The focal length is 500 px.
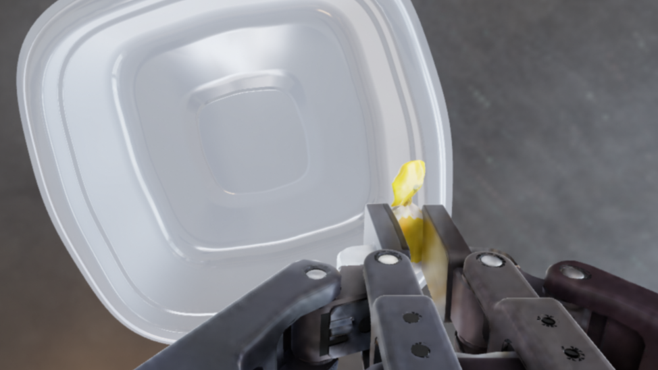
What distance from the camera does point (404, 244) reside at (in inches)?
5.28

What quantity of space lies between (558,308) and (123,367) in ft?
0.949

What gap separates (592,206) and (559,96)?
6.7 centimetres

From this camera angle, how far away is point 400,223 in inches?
6.25

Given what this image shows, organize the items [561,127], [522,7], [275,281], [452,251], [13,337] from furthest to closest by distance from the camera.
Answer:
[13,337] > [561,127] > [522,7] > [452,251] > [275,281]

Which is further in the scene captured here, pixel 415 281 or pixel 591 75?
pixel 591 75

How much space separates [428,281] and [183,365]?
0.291ft

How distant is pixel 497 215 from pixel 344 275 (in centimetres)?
17.7

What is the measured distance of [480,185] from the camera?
0.891ft

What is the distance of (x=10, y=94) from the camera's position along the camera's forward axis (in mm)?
252

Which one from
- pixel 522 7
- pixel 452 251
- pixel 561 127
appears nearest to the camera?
pixel 452 251

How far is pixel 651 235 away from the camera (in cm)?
28.3

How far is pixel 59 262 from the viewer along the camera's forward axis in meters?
0.285

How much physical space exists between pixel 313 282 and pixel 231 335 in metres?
0.024

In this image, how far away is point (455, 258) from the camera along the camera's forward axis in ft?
0.425

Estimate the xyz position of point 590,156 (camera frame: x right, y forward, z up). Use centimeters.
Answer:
(13.9, 26.7, 1.5)

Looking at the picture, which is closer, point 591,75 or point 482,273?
point 482,273

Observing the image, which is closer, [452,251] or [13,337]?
[452,251]

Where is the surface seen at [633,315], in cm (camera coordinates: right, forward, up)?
(6.3, 10.4, -2.7)

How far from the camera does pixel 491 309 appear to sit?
0.345 ft

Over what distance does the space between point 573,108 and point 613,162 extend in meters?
0.039

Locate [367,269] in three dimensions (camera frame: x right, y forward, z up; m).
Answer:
(0.009, 0.117, -0.020)

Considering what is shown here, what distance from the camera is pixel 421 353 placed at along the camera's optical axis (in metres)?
0.082
